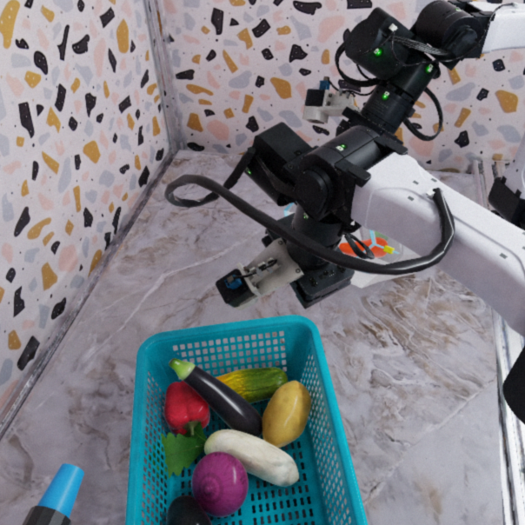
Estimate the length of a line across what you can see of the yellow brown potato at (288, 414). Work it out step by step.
True size ≈ 5.9 cm
Edges: (267, 404), (306, 424)
Size in pixels = √((306 − 267)² + (424 − 404)²) = 44 px
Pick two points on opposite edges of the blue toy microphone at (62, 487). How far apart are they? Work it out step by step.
True size ≈ 2.5 cm
Edges: (49, 483), (77, 493)
Size in pixels = √((77 − 49)² + (493 − 483)²) = 30 px
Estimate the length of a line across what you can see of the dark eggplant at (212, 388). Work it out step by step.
True size ≈ 14.6 cm
Edges: (185, 361), (260, 435)
Size in pixels = √((260 − 185)² + (435 − 361)²) = 105 px
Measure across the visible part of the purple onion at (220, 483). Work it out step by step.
True size ≈ 7.4 cm
Edges: (201, 459), (239, 508)
Size in pixels = √((239 − 201)² + (508 − 459)²) = 62 px
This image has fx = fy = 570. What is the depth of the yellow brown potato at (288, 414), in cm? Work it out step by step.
Depth = focal length × true size ÷ size in pixels = 570 × 5.9 ÷ 44 = 76.4 cm
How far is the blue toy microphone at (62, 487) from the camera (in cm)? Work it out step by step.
Depth = focal length × true size ÷ size in pixels = 570 × 2.5 ÷ 30 = 47.5 cm
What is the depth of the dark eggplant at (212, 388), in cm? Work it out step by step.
Depth = focal length × true size ÷ size in pixels = 570 × 14.6 ÷ 105 = 79.3 cm
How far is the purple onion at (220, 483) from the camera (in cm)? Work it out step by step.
Depth = focal length × true size ÷ size in pixels = 570 × 7.4 ÷ 62 = 68.0 cm
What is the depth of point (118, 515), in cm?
73.0
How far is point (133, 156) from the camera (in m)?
1.261
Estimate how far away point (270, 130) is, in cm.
58.9
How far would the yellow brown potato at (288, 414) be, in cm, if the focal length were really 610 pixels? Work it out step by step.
Depth = focal length × true size ÷ size in pixels = 610 × 5.9 ÷ 44 = 81.8 cm
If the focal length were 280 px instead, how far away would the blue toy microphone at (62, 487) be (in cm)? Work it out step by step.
Depth = focal length × true size ÷ size in pixels = 280 × 2.5 ÷ 30 = 23.3 cm
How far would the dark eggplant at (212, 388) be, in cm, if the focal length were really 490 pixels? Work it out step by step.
Depth = focal length × true size ÷ size in pixels = 490 × 14.6 ÷ 105 = 68.1 cm
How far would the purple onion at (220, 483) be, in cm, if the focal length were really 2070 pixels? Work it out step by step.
Depth = focal length × true size ÷ size in pixels = 2070 × 7.4 ÷ 62 = 247.1 cm
